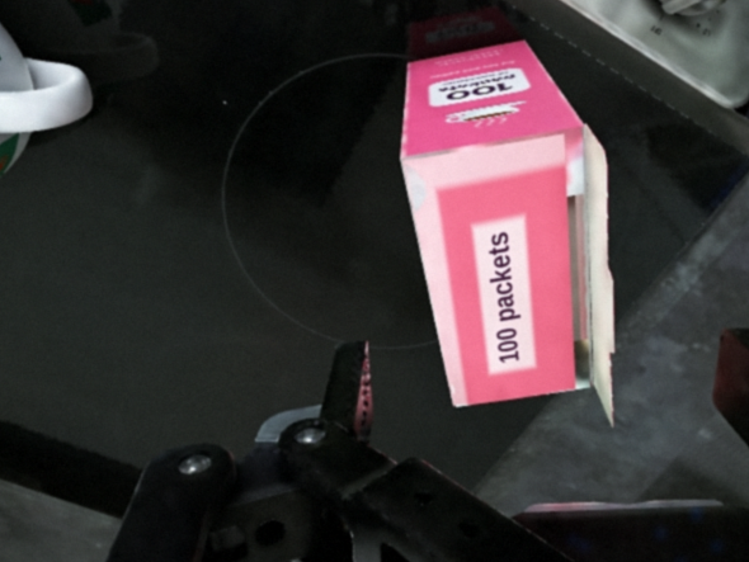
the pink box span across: 7.4 centimeters.
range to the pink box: 24.3 centimeters.
